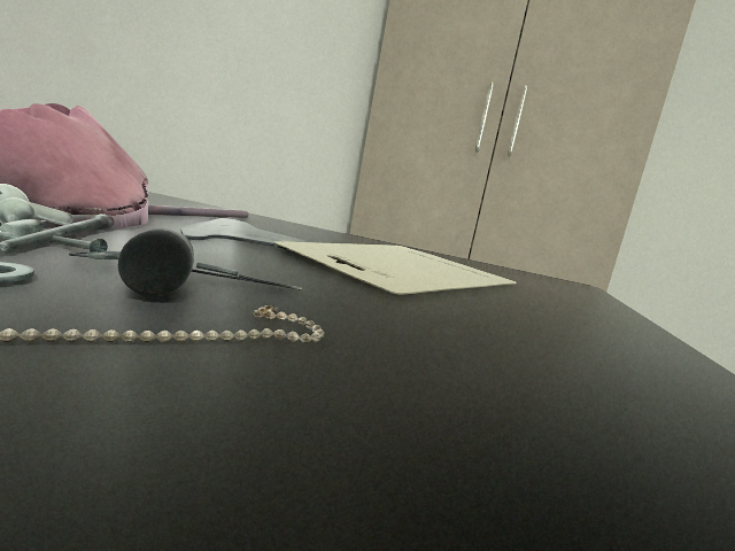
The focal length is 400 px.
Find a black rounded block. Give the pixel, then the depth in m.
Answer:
(141, 265), 0.103 m

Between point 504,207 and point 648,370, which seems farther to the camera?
point 504,207

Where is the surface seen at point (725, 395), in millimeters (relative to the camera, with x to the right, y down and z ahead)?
(105, 35, 119)

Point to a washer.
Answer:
[14,272]

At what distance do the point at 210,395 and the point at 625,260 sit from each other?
1.730m

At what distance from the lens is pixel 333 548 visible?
45mm

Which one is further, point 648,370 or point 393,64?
point 393,64

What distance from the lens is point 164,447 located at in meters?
0.055

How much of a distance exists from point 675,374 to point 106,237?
0.736ft

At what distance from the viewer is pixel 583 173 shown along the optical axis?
39.10 inches

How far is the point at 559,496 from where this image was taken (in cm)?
6.0

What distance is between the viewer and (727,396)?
119 mm

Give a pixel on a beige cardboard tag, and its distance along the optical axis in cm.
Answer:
(419, 273), 21.6 cm

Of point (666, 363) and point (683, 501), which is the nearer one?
point (683, 501)

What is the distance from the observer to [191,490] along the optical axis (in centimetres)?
4.9

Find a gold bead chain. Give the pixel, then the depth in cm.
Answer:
(293,317), 11.2 cm

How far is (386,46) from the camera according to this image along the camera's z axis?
1084 millimetres

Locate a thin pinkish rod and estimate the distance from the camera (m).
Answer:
(170, 209), 0.274 m

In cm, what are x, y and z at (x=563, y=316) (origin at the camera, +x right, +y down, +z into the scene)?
(9.1, 1.9, 18.8)

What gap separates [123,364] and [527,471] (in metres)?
0.073

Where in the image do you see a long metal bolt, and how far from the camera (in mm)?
(93, 223), 178 mm

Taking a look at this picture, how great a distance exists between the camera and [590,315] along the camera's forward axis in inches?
7.98
